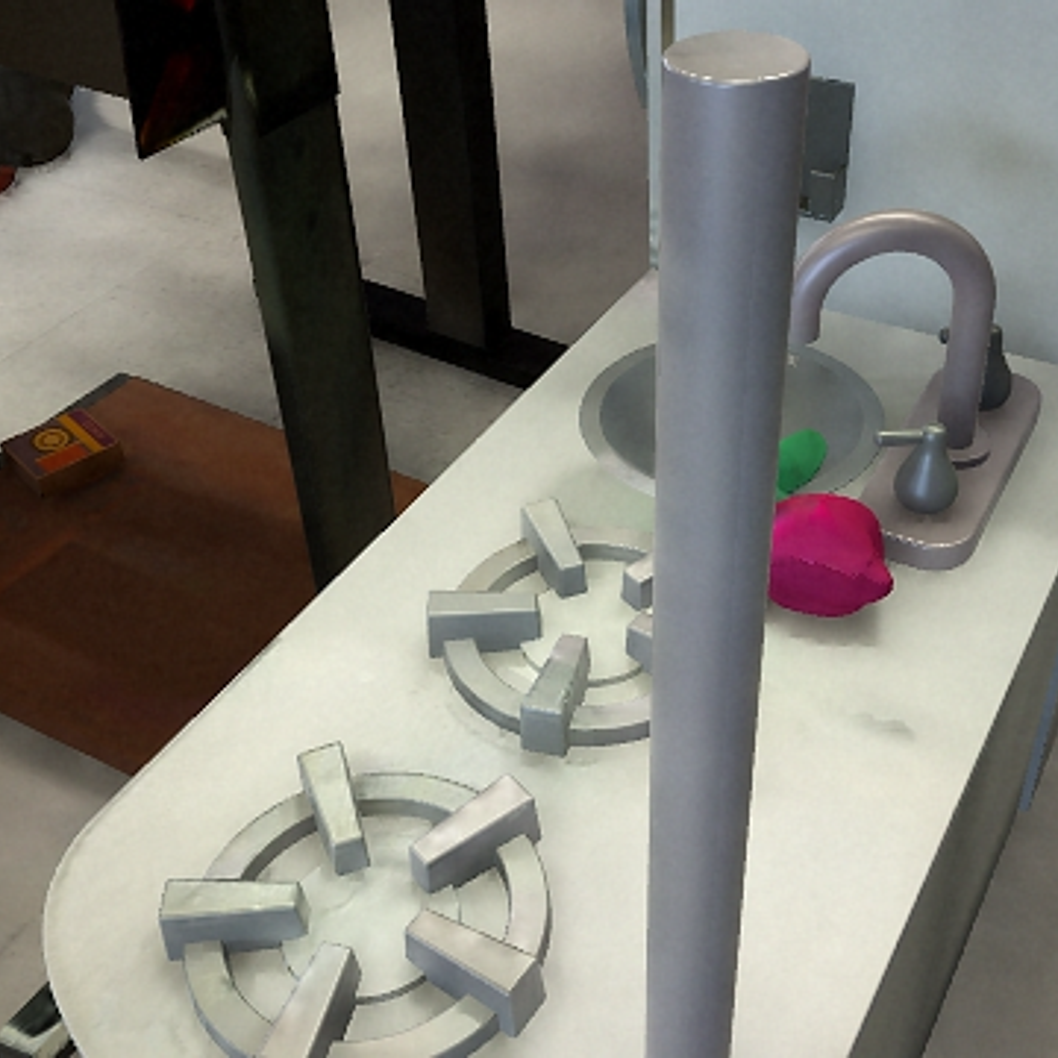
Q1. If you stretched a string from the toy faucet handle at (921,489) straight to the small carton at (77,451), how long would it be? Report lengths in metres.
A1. around 0.974 m

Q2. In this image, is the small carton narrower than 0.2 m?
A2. yes

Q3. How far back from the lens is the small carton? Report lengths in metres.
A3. around 1.380 m

